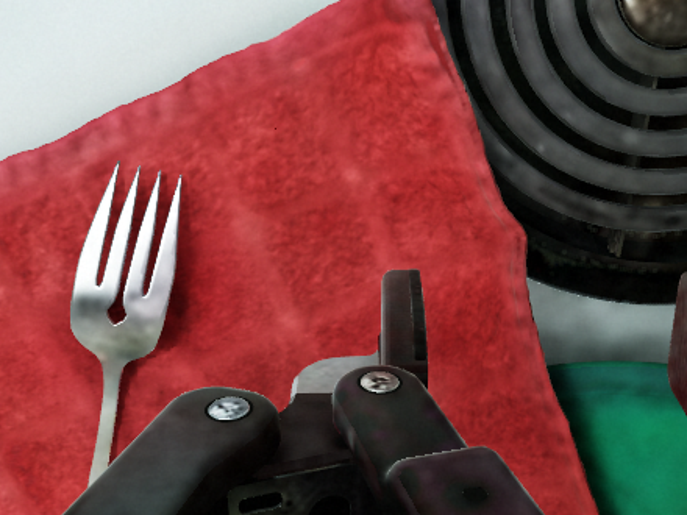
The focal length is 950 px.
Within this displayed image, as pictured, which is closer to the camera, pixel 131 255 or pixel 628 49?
pixel 628 49

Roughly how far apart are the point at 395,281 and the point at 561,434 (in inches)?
4.84

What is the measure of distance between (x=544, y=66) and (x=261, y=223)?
9.1 centimetres

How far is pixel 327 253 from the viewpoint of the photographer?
0.907 ft

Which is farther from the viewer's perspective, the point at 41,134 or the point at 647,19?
the point at 41,134

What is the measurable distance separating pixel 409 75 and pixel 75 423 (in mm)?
151

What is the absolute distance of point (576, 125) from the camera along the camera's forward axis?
0.25 meters

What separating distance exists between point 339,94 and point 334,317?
0.07 metres

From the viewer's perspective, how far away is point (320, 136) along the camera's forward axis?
0.865 ft

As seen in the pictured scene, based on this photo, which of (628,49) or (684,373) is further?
(628,49)

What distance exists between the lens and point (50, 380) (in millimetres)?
295

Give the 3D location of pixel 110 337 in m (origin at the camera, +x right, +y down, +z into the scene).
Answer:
(-0.065, 0.022, 0.273)

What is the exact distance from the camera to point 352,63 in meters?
0.25

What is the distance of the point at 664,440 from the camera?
0.26 metres

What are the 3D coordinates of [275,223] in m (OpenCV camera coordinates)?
(-0.019, -0.010, 0.274)

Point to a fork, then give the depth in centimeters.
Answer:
(133, 330), 27.1 centimeters

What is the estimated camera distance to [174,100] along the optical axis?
261 millimetres

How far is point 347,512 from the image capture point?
0.12 meters
